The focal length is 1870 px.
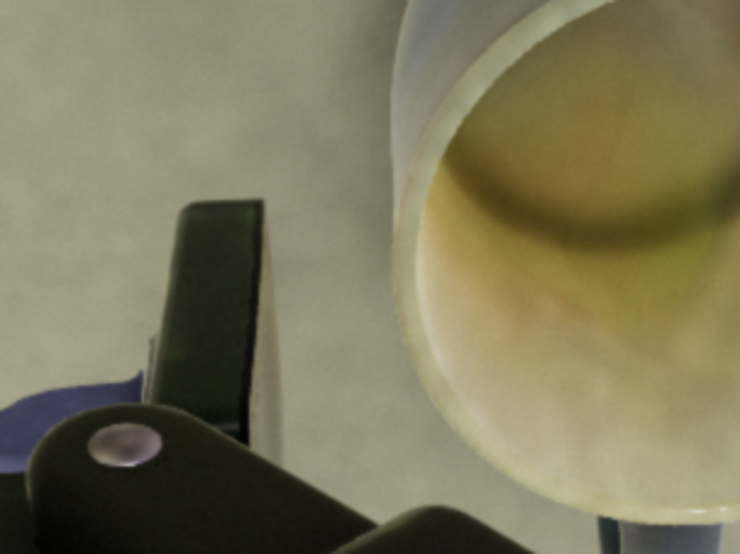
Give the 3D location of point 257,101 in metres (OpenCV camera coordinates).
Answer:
(-0.015, -0.023, 0.245)

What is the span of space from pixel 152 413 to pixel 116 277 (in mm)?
143

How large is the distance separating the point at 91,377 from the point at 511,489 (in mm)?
63

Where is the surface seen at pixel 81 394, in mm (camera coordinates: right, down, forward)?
(-20, 8, 128)

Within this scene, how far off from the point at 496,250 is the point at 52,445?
5.07 inches

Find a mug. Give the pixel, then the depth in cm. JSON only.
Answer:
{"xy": [623, 25], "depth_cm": 23.4}

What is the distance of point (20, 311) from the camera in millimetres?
257

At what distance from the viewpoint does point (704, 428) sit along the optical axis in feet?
0.68

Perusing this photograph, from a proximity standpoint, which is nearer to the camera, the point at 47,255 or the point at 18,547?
the point at 18,547

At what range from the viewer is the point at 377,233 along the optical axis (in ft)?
0.83

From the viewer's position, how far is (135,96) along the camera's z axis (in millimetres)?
244

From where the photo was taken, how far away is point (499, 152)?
241 mm

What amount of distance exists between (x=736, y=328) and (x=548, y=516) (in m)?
0.06

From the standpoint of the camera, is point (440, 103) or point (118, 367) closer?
point (440, 103)

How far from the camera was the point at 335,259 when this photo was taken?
0.26m

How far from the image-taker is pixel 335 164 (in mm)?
249

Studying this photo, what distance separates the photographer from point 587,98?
23.8cm

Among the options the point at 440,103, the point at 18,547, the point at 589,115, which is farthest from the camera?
the point at 589,115
